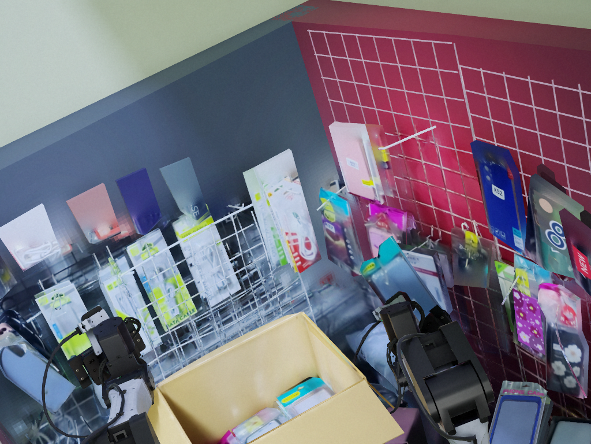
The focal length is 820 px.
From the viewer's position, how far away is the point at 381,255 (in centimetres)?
163.6

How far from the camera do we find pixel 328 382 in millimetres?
1641

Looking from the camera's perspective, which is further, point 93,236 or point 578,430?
point 93,236

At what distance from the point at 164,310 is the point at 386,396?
630 mm

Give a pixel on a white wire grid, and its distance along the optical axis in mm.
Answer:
(509, 101), 1377 mm

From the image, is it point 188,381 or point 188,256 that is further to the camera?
point 188,256

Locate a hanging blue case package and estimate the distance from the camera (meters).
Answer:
(492, 182), 1.383 meters

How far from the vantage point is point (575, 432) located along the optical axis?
58.51 inches

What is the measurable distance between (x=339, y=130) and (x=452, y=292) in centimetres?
46.0

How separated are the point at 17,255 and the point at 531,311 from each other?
3.151ft

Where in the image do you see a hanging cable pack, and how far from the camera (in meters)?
(275, 176), 1.718 meters

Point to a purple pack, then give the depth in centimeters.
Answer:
(146, 213), 163.7 centimeters

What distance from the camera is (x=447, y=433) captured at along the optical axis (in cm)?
111.9

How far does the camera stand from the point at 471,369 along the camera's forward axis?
111.1 centimetres

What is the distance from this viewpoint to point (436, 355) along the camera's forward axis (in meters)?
1.164

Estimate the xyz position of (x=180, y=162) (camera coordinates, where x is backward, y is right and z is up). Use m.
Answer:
(-1.649, -0.232, 0.119)

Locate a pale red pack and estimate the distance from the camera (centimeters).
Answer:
(96,208), 160.4 centimeters

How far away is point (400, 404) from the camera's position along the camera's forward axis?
2.032 metres

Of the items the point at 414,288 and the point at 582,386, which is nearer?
the point at 582,386

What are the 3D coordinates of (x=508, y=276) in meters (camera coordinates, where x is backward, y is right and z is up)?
(-1.612, 0.419, -0.106)

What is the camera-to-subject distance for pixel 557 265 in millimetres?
1313

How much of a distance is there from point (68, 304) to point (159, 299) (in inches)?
7.20
